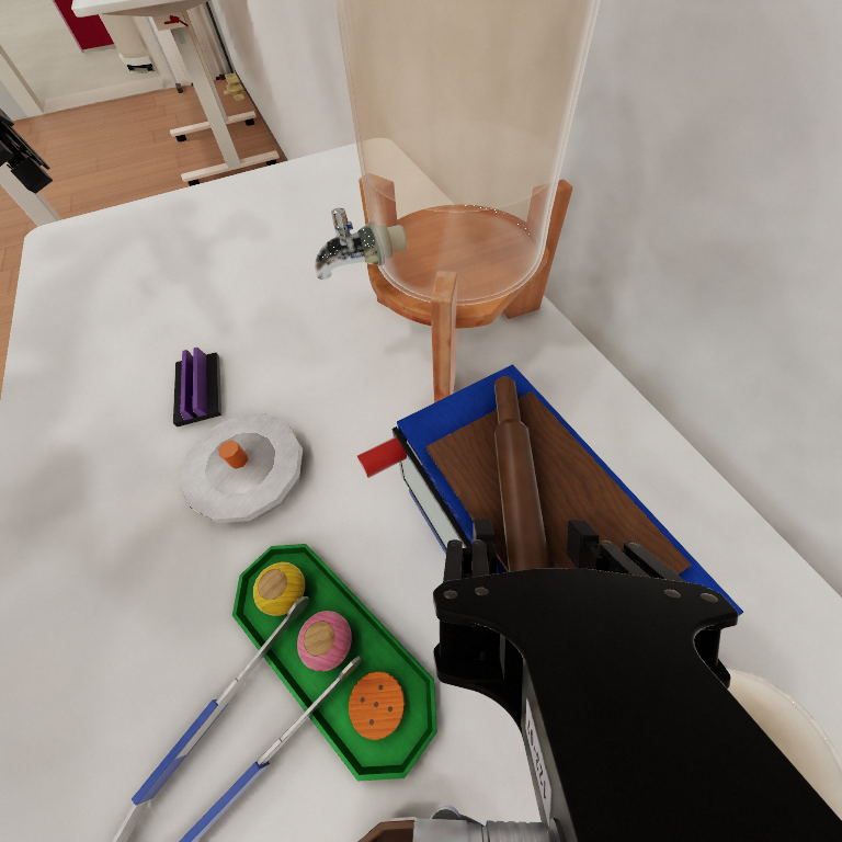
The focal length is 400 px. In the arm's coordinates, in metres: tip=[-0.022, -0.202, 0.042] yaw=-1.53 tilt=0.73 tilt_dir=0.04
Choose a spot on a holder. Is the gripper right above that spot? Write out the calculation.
Holder: at (204, 380)
Going straight down, the gripper lands at: (525, 546)
Gap right in the image ~ -0.287 m
Gap up in the image ~ 0.200 m
Image right, in the arm's axes = (cos(yaw), sin(yaw)) = (cos(-1.53), sin(-1.53)) = (0.041, -0.999)
Image up, in the arm's axes = (-sin(yaw), cos(yaw)) = (0.999, 0.041)
Move = gap right * image right + gap up * image up = -0.287 * (0.041, -0.999) + 0.200 * (0.999, 0.041) = (0.188, 0.295) m
New position = tip + move = (-0.022, -0.202) + (0.188, 0.295) = (0.166, 0.093) m
Distance to move = sqrt(0.188**2 + 0.295**2) = 0.350 m
Lined up (within 0.02 m)? 0.350 >= 0.02, so no
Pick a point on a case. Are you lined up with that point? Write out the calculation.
Case: at (410, 431)
Going straight down, the gripper lands at: (525, 546)
Gap right in the image ~ -0.061 m
Gap up in the image ~ 0.072 m
Image right, in the arm's axes = (cos(yaw), sin(yaw)) = (cos(-1.53), sin(-1.53)) = (0.041, -0.999)
Image up, in the arm's axes = (-sin(yaw), cos(yaw)) = (0.999, 0.041)
Move = gap right * image right + gap up * image up = -0.061 * (0.041, -0.999) + 0.072 * (0.999, 0.041) = (0.069, 0.064) m
New position = tip + move = (-0.022, -0.202) + (0.069, 0.064) = (0.047, -0.138) m
Distance to move = sqrt(0.069**2 + 0.064**2) = 0.094 m
Lined up (within 0.02 m)? 0.094 >= 0.02, so no
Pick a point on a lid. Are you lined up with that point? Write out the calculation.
Lid: at (241, 451)
Going straight down, the gripper lands at: (525, 546)
Gap right in the image ~ -0.209 m
Gap up in the image ~ 0.102 m
Image right, in the arm's axes = (cos(yaw), sin(yaw)) = (cos(-1.53), sin(-1.53)) = (0.041, -0.999)
Image up, in the arm's axes = (-sin(yaw), cos(yaw)) = (0.999, 0.041)
Move = gap right * image right + gap up * image up = -0.209 * (0.041, -0.999) + 0.102 * (0.999, 0.041) = (0.093, 0.213) m
New position = tip + move = (-0.022, -0.202) + (0.093, 0.213) = (0.071, 0.011) m
Distance to move = sqrt(0.093**2 + 0.213**2) = 0.232 m
Lined up (within 0.02 m)? 0.232 >= 0.02, so no
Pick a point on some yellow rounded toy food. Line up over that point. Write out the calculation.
Yellow rounded toy food: at (280, 594)
Going straight down, the gripper lands at: (525, 546)
Gap right in the image ~ -0.155 m
Gap up in the image ~ -0.009 m
Image right, in the arm's axes = (cos(yaw), sin(yaw)) = (cos(-1.53), sin(-1.53)) = (0.041, -0.999)
Image up, in the arm's axes = (-sin(yaw), cos(yaw)) = (0.999, 0.041)
Move = gap right * image right + gap up * image up = -0.155 * (0.041, -0.999) + (-0.009) * (0.999, 0.041) = (-0.015, 0.154) m
New position = tip + move = (-0.022, -0.202) + (-0.015, 0.154) = (-0.037, -0.048) m
Distance to move = sqrt((-0.015)**2 + 0.154**2) = 0.155 m
Lined up already (within 0.02 m)? 0.155 >= 0.02, so no
